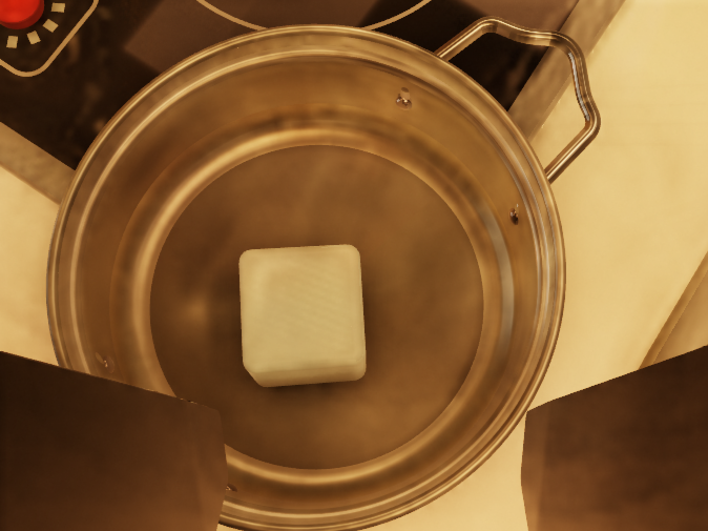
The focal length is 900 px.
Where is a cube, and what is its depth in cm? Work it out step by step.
Location: (314, 306)
Edge pixels: (297, 247), (305, 383)
Size in pixels = sqrt((305 - 297)^2 + (383 - 247)^2) = 136 px
Actual size ≈ 2.9 cm
Distance from the camera = focal length * actual size / size in pixels = 900 * 2.9 / 136 = 19.2 cm
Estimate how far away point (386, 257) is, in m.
0.205
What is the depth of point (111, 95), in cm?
21.4
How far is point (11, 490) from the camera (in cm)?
5.7
